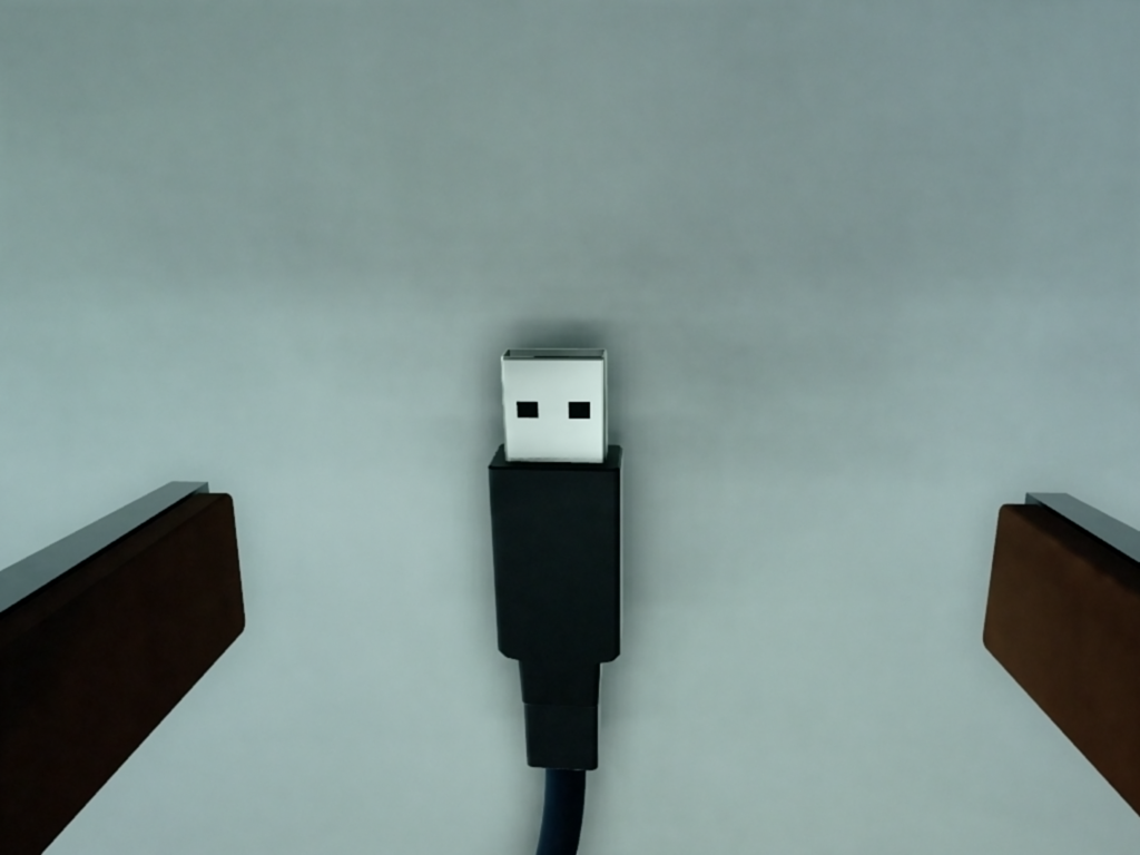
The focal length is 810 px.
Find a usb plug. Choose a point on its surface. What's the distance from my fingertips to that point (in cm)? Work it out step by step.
Where the fingertips would meet: pixel (607, 567), depth ≈ 8.1 cm
Usb plug: pixel (536, 562), depth ≈ 9.8 cm
Ahead = object depth - fingertip depth = 9.8 - 8.1 = 1.7 cm
Right of the fingertips ≈ -0.8 cm
Down from the fingertips ≈ 0.2 cm
Total distance = sqrt(ahead^2 + right^2 + down^2) = sqrt(1.7^2 + (-0.8)^2 + 0.2^2) = 1.9 cm
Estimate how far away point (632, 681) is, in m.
0.113
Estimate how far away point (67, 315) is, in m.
0.102
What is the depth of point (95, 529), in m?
0.068
